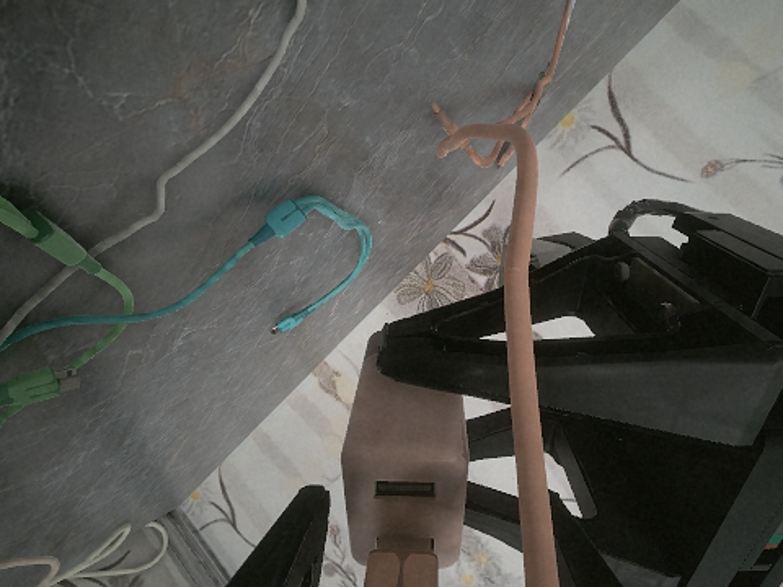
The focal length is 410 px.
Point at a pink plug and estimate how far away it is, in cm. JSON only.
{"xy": [397, 454], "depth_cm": 8.1}
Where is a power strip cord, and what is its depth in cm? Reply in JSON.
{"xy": [84, 574], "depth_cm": 57.8}
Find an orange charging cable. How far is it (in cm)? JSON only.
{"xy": [544, 563], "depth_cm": 4.4}
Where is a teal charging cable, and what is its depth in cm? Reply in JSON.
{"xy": [276, 220], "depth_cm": 22.5}
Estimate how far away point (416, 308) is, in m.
0.605
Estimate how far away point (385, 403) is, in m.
0.091
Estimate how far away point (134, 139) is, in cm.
14.8
